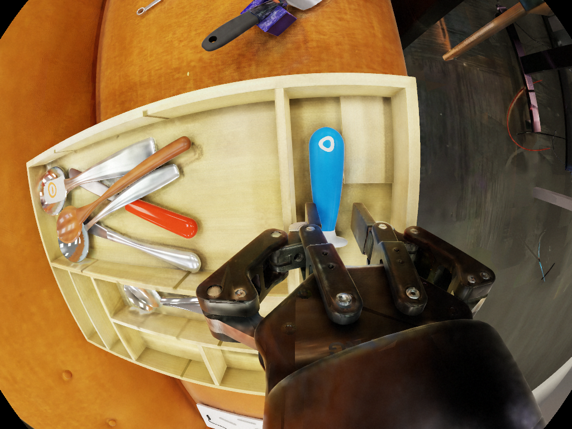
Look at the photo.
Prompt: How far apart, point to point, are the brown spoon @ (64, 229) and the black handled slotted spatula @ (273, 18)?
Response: 360 millimeters.

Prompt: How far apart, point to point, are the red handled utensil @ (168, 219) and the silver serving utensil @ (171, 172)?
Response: 40 millimeters.

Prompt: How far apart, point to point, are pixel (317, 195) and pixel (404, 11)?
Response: 417 millimeters.

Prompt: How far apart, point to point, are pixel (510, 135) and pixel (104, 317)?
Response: 1355 millimeters.

